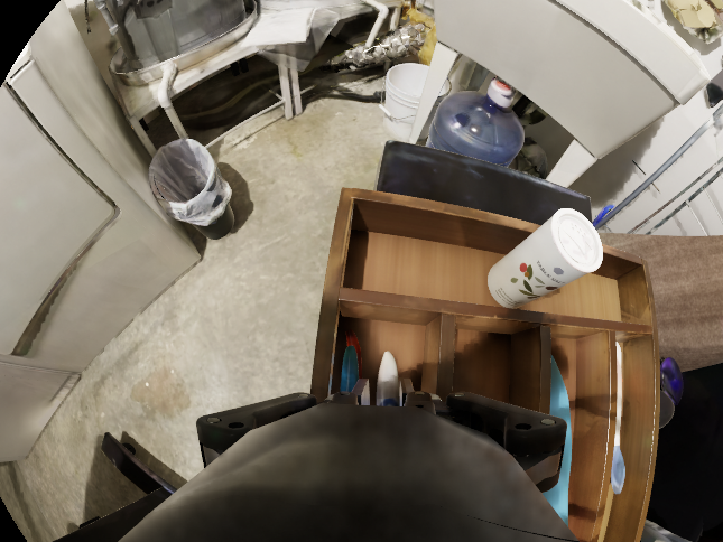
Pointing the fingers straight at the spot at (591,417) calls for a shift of 6.4 in to the right and 1.4 in down.
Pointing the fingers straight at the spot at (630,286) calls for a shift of 9.5 in to the right and 2.8 in up.
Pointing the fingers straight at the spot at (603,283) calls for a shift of 8.5 in to the right and 2.9 in up.
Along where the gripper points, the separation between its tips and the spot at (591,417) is 0.6 in.
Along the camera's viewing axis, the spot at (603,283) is 10.1 in out.
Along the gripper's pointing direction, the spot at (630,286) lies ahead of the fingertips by 2.3 in.
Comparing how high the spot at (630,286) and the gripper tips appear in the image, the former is higher.
